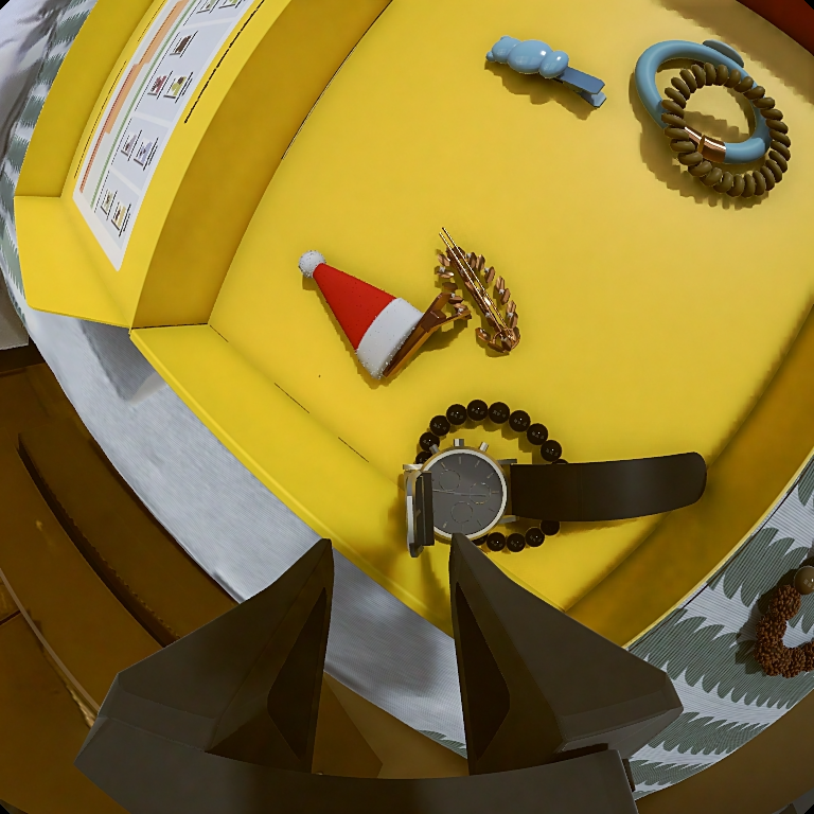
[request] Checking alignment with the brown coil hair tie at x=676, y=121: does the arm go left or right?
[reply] Right, that's it.
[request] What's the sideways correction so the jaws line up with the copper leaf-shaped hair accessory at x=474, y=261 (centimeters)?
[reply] 3 centimeters to the right or so.
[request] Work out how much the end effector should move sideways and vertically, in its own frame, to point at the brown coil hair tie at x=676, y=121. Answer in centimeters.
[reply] It's 11 centimeters to the right and 15 centimeters up in the gripper's frame.
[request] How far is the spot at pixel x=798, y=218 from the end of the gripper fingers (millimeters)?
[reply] Around 214 millimeters, I'd say.
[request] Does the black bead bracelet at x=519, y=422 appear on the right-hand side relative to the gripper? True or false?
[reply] true
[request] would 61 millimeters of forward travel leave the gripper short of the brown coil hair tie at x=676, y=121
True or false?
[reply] false
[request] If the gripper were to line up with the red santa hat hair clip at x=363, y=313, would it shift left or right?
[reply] From what I can see, left.
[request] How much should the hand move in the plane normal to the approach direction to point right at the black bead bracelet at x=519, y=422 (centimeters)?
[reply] The in-plane displacement from the gripper axis to the black bead bracelet at x=519, y=422 amounts to 5 centimeters to the right and 2 centimeters up.
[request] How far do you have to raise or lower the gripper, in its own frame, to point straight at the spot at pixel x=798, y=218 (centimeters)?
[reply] The up/down move of the end effector in its own frame that lines it up with the spot at pixel x=798, y=218 is 12 centimeters up.
